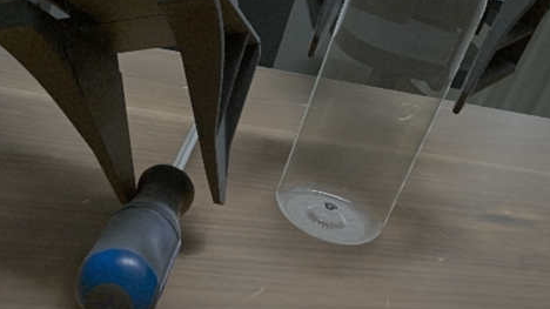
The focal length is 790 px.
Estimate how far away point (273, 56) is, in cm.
86.0
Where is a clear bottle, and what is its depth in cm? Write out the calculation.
Location: (374, 79)
Edges: (318, 73), (435, 115)
Span in pixels = sqrt((435 - 318)**2 + (115 - 73)**2) = 124 px
Physical span ~ 6.0 cm
Depth = focal length * physical span / span in pixels = 790 * 6.0 / 124 = 38.2 cm
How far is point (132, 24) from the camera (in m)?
0.345
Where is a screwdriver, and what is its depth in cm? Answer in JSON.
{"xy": [132, 262], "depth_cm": 29.7}
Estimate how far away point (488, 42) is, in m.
0.380
